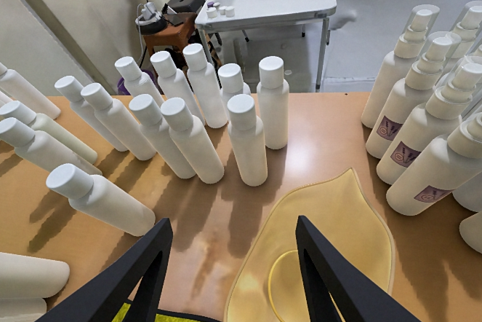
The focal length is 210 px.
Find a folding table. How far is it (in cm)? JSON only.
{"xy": [259, 4], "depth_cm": 110.1}
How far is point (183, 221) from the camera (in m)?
0.277
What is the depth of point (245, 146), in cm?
21.3
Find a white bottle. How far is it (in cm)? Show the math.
Pixel: (38, 153)
Opposite edges: (39, 167), (54, 138)
Span in the image = sqrt((54 - 39)^2 + (167 - 138)^2) = 33 px
Real span: about 4.1 cm
Depth = focal length * real span / span in the image = 210 * 4.1 / 33 = 26.1 cm
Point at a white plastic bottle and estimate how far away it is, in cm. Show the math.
Pixel: (113, 209)
Opposite edges: (106, 222), (121, 189)
Span in the image = sqrt((121 - 106)^2 + (222 - 189)^2) = 36 px
Real span: about 3.7 cm
Depth = focal length * real span / span in the image = 210 * 3.7 / 36 = 21.6 cm
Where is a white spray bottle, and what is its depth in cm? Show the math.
Pixel: (435, 180)
Opposite edges: (428, 144), (457, 187)
Span in the image = sqrt((457 - 428)^2 + (187 - 144)^2) = 52 px
Real span: about 4.4 cm
Depth = focal length * real span / span in the image = 210 * 4.4 / 52 = 17.8 cm
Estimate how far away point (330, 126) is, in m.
0.327
